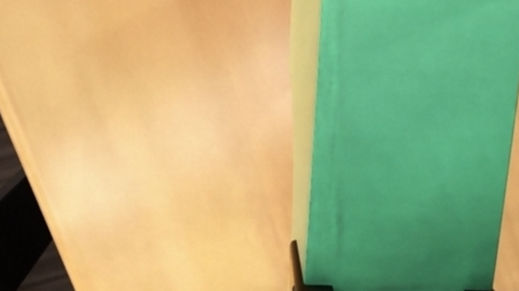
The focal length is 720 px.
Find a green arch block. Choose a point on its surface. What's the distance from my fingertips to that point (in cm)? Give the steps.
Where the fingertips would meet: at (371, 279), depth ≈ 16.6 cm
Green arch block: at (361, 16), depth ≈ 12.7 cm
Ahead = object depth − fingertip depth = 12.7 − 16.6 = -3.9 cm
Right of the fingertips ≈ -0.9 cm
Down from the fingertips ≈ -5.4 cm
Straight-line distance = √(ahead² + right² + down²) = √((-3.9)² + (-0.9)² + (-5.4)²) = 6.7 cm
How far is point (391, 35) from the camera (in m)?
0.127
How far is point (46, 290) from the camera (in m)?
1.457
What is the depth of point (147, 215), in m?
0.280
